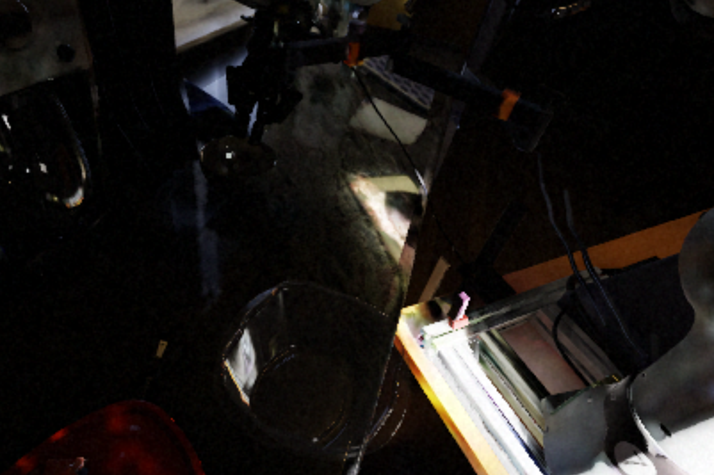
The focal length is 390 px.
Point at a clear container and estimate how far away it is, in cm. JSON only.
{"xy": [324, 383], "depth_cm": 43.0}
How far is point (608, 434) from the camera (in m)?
0.395
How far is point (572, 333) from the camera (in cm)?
62.6
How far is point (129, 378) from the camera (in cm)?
40.8
